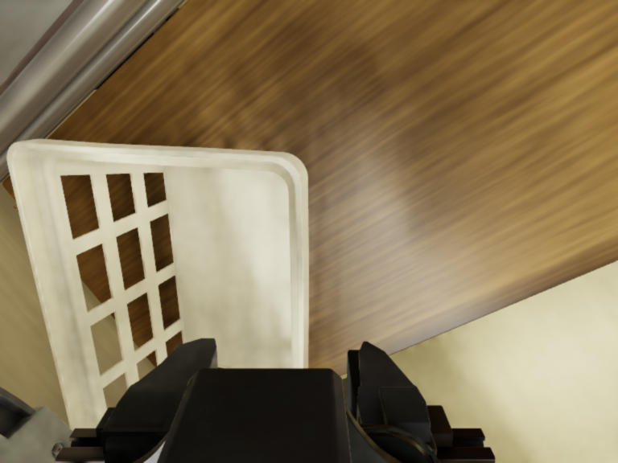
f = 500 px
For my depth test, please say which of the surface at (x=463, y=444) and the surface at (x=220, y=207) is the farther object. -> the surface at (x=220, y=207)
So how far is the surface at (x=463, y=444) from the white plastic basket located at (x=243, y=255) in m? -> 0.131 m
What's the depth to the white plastic basket located at (x=243, y=255) in m? -> 0.225 m
Taking depth into account, what's the distance between the surface at (x=293, y=227) and the surface at (x=378, y=116) in m? -> 0.063 m
What's the camera depth reading for the surface at (x=378, y=116) in m? -> 0.188 m
